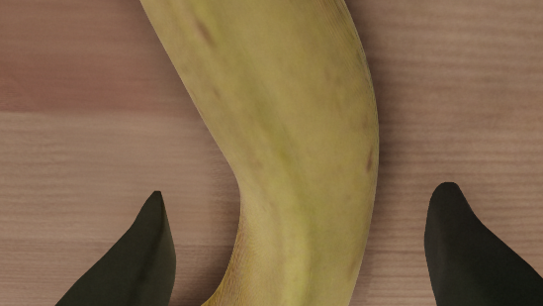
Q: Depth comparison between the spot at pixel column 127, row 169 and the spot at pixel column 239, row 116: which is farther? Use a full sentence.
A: Depth comparison of the spot at pixel column 127, row 169 and the spot at pixel column 239, row 116: the farther is the spot at pixel column 127, row 169.
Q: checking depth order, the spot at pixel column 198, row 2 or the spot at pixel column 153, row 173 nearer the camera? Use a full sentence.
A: Between the spot at pixel column 198, row 2 and the spot at pixel column 153, row 173, the one closer to the camera is the spot at pixel column 198, row 2.
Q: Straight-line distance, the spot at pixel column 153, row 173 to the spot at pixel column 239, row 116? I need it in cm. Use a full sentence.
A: The vector from the spot at pixel column 153, row 173 to the spot at pixel column 239, row 116 has a length of 6.1 centimeters.
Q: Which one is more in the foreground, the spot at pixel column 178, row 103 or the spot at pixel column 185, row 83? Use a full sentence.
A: Between the spot at pixel column 178, row 103 and the spot at pixel column 185, row 83, the one that comes first in depth is the spot at pixel column 185, row 83.
